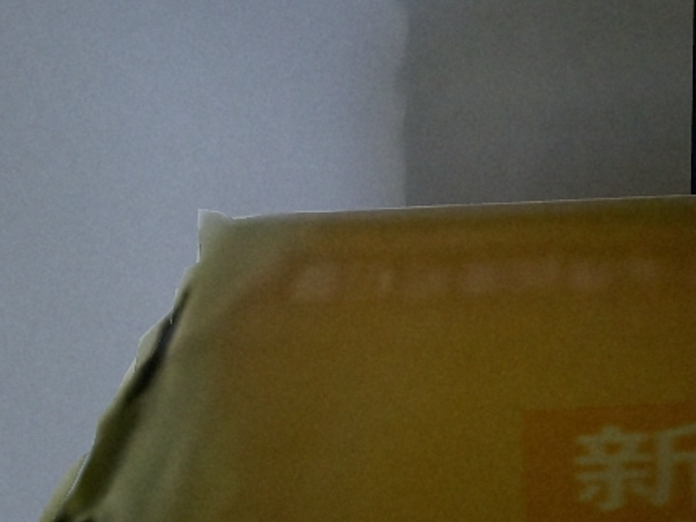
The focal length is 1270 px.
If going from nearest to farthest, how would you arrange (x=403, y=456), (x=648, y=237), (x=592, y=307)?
(x=403, y=456)
(x=592, y=307)
(x=648, y=237)

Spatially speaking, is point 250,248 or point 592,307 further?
point 250,248

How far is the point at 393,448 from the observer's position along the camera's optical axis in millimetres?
274

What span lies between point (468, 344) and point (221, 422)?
0.060 m

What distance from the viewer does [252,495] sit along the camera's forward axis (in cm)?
26.7

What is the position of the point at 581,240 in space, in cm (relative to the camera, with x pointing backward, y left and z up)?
(-33.1, -6.2, 0.5)

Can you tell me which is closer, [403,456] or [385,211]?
[403,456]

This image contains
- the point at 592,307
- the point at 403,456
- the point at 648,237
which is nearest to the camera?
the point at 403,456

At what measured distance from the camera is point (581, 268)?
1.053ft

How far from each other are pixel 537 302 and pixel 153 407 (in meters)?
0.095

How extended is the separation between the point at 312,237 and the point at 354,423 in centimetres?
7.5

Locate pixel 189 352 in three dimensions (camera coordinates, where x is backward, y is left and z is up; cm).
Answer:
(-30.8, 3.8, -2.2)

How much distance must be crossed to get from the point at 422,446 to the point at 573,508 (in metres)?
0.037

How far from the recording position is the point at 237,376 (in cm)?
29.9

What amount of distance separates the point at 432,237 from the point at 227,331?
62 mm

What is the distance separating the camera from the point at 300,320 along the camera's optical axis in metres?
0.314

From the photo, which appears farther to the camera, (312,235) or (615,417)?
(312,235)

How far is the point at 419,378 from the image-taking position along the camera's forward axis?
0.292m

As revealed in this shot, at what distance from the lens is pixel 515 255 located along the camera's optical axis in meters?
0.328

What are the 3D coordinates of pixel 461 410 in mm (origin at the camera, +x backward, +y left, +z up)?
(-282, -25, -34)

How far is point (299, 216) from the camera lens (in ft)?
1.152

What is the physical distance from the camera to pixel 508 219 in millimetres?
342
